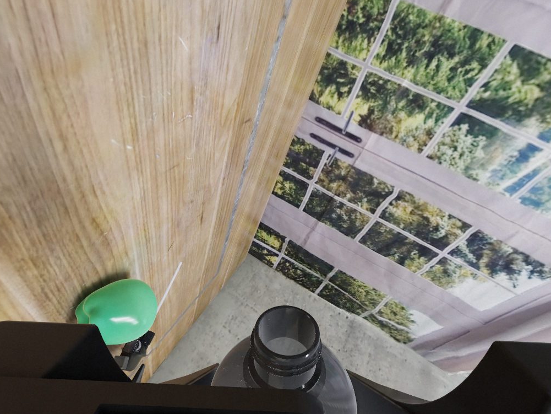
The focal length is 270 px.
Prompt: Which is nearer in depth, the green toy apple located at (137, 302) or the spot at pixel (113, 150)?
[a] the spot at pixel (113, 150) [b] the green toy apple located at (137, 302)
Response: [a]

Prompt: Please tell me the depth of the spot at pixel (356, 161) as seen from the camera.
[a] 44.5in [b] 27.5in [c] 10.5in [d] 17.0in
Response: [b]

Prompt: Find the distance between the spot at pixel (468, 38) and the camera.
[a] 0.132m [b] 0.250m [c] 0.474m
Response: [c]

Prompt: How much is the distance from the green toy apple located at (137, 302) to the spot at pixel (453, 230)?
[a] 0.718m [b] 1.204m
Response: [a]

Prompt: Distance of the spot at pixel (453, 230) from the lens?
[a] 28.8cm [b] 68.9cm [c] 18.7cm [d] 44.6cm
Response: [b]

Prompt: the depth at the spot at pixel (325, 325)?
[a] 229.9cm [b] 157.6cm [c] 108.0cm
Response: [c]

